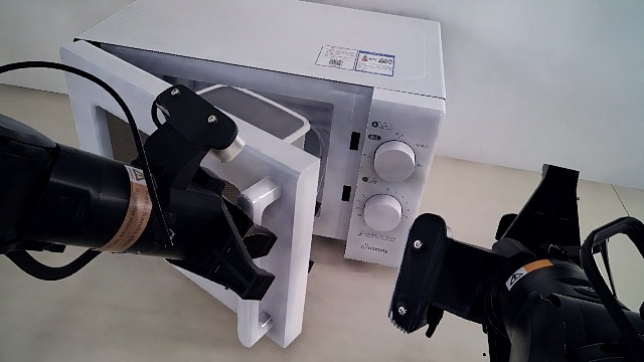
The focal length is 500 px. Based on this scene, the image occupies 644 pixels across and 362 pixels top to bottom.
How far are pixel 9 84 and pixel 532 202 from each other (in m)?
1.032

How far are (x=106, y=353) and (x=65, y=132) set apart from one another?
487mm

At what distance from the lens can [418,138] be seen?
0.544m

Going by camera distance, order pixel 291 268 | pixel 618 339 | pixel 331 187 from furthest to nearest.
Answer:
pixel 331 187, pixel 291 268, pixel 618 339

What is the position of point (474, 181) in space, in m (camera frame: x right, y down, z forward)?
(0.268, 0.001, 0.877)

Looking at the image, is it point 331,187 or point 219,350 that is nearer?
point 219,350

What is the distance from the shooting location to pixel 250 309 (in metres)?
0.478

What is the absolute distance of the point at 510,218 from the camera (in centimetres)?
37.0

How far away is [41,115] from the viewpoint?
91.9cm

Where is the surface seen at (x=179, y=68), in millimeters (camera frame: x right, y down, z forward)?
(-165, -130, 578)

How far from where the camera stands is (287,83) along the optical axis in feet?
1.857

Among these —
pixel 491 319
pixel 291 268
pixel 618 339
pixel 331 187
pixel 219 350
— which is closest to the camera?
pixel 618 339

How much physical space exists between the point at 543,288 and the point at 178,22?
22.02 inches

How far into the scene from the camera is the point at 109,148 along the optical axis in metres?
0.610

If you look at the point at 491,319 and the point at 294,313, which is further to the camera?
the point at 294,313

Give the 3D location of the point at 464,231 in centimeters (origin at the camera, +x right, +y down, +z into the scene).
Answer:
(21.8, 7.8, 76.4)

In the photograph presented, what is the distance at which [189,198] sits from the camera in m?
0.330

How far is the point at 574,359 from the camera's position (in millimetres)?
181

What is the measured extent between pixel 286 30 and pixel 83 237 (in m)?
0.450

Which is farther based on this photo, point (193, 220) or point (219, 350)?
point (219, 350)

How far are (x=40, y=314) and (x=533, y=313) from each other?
1.840ft

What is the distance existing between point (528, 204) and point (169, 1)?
0.579 m

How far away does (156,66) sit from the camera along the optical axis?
581 millimetres
